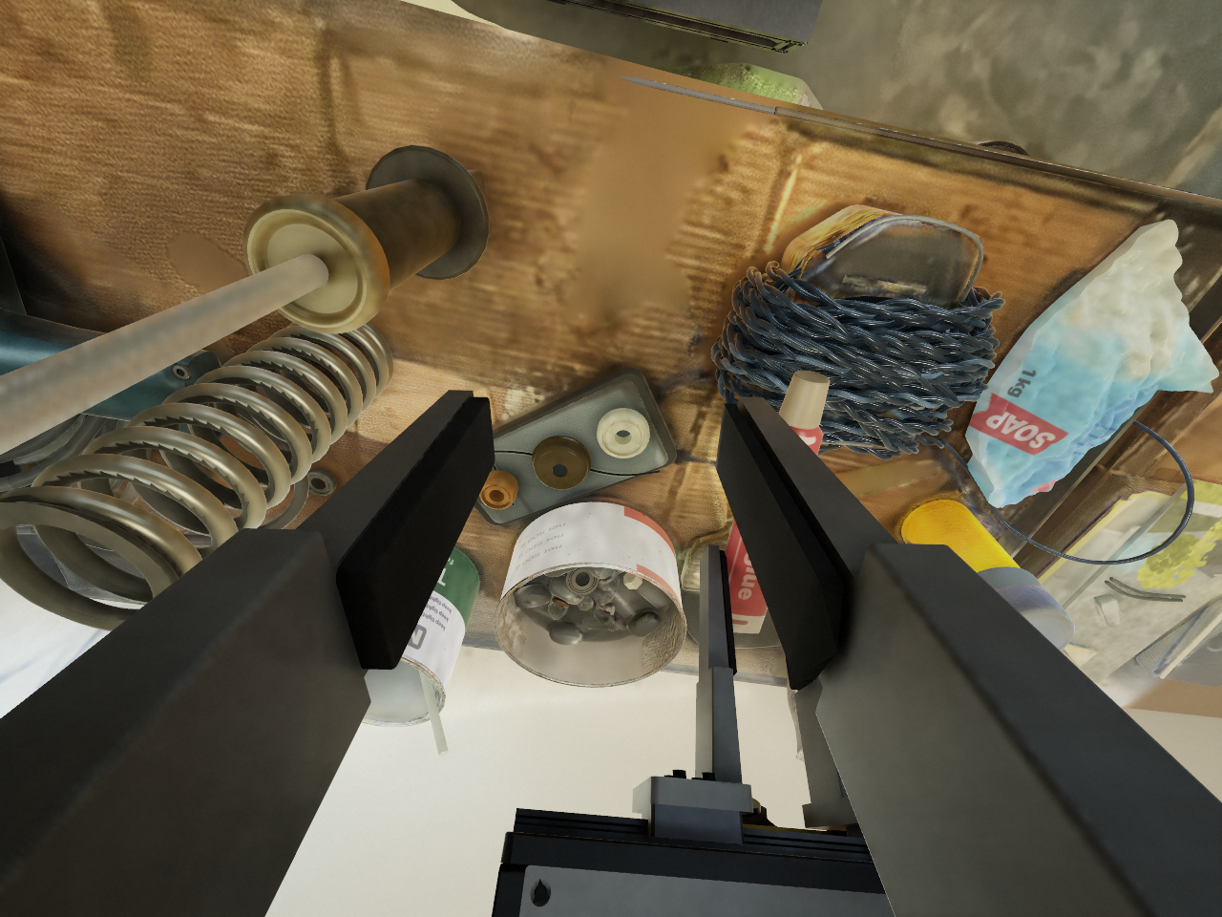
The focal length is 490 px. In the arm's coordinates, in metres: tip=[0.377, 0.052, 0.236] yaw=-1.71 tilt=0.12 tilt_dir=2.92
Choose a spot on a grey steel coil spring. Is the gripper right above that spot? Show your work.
Grey steel coil spring: pixel (102, 460)
Spot straight below the gripper: (619, 217)
Offset right in the image ≈ -0.179 m
Offset up in the image ≈ -0.057 m
Image right, in the arm's axes = (cos(yaw), sin(yaw)) = (cos(-1.71), sin(-1.71)) = (-0.139, -0.990)
Image up, in the arm's axes = (-sin(yaw), cos(yaw)) = (0.990, -0.139)
Move = offset right × image right + offset up × image up = -0.179 × (-0.139, -0.990) + (-0.057) × (0.990, -0.139) = (-0.032, 0.185) m
Goal = tip + move = (0.377, 0.052) + (-0.032, 0.185) = (0.345, 0.237) m
Distance to move = √((-0.032)² + 0.185²) = 0.188 m
Lined up (within 0.02 m)? 0.188 ≥ 0.02, so no
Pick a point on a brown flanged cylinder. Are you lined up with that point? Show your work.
Brown flanged cylinder: pixel (387, 244)
Spot straight below the gripper: (619, 217)
Offset right in the image ≈ -0.078 m
Offset up in the image ≈ 0.009 m (measured parallel to the ground, though from here the point appears below the landing spot)
Image right, in the arm's axes = (cos(yaw), sin(yaw)) = (cos(-1.71), sin(-1.71)) = (-0.139, -0.990)
Image up, in the arm's axes = (-sin(yaw), cos(yaw)) = (0.990, -0.139)
Move = offset right × image right + offset up × image up = -0.078 × (-0.139, -0.990) + 0.009 × (0.990, -0.139) = (0.020, 0.076) m
Goal = tip + move = (0.377, 0.052) + (0.020, 0.076) = (0.397, 0.128) m
Distance to move = √(0.020² + 0.076²) = 0.079 m
Lined up (within 0.02 m)? 0.079 ≥ 0.02, so no
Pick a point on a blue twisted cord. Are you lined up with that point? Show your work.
Blue twisted cord: pixel (902, 371)
Spot straight below the gripper: (619, 217)
Offset right in the image ≈ 0.141 m
Offset up in the image ≈ -0.053 m
Image right, in the arm's axes = (cos(yaw), sin(yaw)) = (cos(-1.71), sin(-1.71)) = (-0.139, -0.990)
Image up, in the arm's axes = (-sin(yaw), cos(yaw)) = (0.990, -0.139)
Move = offset right × image right + offset up × image up = 0.141 × (-0.139, -0.990) + (-0.053) × (0.990, -0.139) = (-0.072, -0.132) m
Goal = tip + move = (0.377, 0.052) + (-0.072, -0.132) = (0.305, -0.080) m
Distance to move = √((-0.072)² + (-0.132)²) = 0.150 m
Lined up (within 0.02 m)? 0.150 ≥ 0.02, so no
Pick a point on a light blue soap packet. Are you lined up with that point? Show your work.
Light blue soap packet: pixel (1074, 341)
Spot straight below the gripper: (619, 217)
Offset right in the image ≈ 0.266 m
Offset up in the image ≈ -0.056 m
Image right, in the arm's axes = (cos(yaw), sin(yaw)) = (cos(-1.71), sin(-1.71)) = (-0.139, -0.990)
Image up, in the arm's axes = (-sin(yaw), cos(yaw)) = (0.990, -0.139)
Move = offset right × image right + offset up × image up = 0.266 × (-0.139, -0.990) + (-0.056) × (0.990, -0.139) = (-0.092, -0.256) m
Goal = tip + move = (0.377, 0.052) + (-0.092, -0.256) = (0.285, -0.204) m
Distance to move = √((-0.092)² + (-0.256)²) = 0.272 m
Lined up (within 0.02 m)? 0.272 ≥ 0.02, so no
